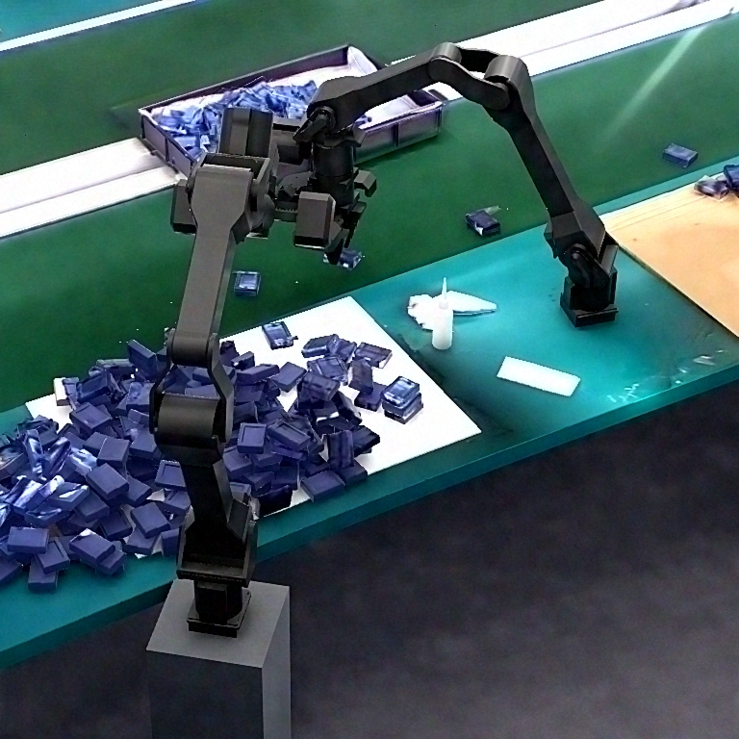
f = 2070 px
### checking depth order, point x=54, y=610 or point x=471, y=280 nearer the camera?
Point x=54, y=610.

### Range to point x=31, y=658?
Approx. 3.44 meters.

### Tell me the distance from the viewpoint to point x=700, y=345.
Approx. 2.92 meters.

